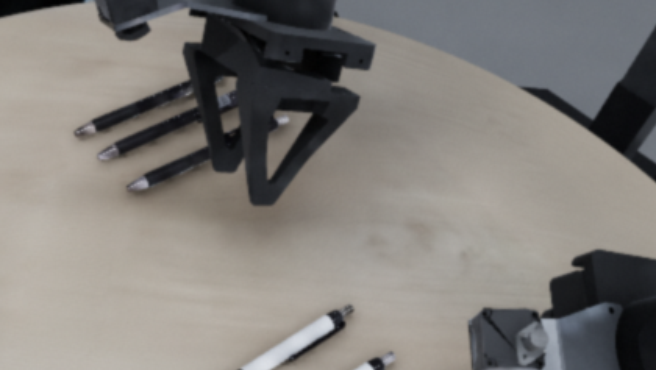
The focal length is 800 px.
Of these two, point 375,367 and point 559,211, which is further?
point 559,211

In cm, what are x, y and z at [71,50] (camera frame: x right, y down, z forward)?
(-21.6, -11.4, 65.9)

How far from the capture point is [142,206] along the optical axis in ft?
1.876

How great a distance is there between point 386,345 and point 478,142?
0.686 feet

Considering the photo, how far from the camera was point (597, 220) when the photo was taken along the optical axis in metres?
0.634

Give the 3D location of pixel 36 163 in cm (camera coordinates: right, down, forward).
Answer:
(-21.8, -1.7, 58.0)

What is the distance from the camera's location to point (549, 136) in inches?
26.91

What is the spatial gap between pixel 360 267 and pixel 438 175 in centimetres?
11.3

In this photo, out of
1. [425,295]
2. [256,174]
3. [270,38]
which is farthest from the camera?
[425,295]

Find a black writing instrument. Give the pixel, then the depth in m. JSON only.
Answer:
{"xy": [186, 164], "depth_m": 0.591}

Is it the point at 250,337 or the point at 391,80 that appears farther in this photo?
the point at 391,80

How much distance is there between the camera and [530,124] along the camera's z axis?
0.689 meters

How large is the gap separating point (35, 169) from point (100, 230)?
0.075 metres

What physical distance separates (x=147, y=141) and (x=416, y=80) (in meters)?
0.241

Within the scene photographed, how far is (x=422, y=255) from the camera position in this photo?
0.587 metres

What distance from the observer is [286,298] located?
1.786ft

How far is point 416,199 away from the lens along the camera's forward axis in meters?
0.619

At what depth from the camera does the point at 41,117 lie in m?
0.608
